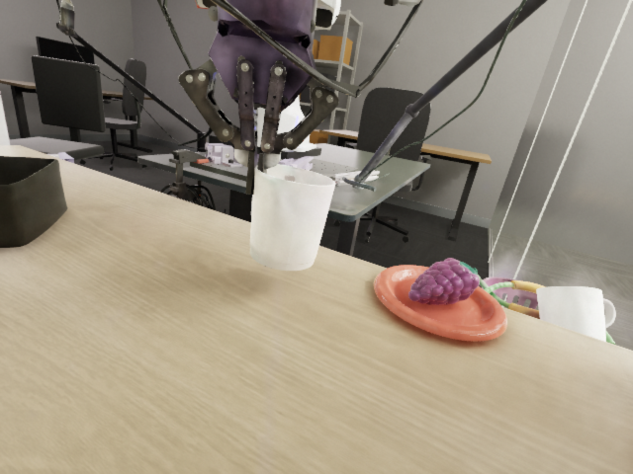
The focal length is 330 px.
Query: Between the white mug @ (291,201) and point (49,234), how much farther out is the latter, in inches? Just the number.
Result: 3.9
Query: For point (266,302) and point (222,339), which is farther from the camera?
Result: point (266,302)
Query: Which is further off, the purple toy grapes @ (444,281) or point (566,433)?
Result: purple toy grapes @ (444,281)
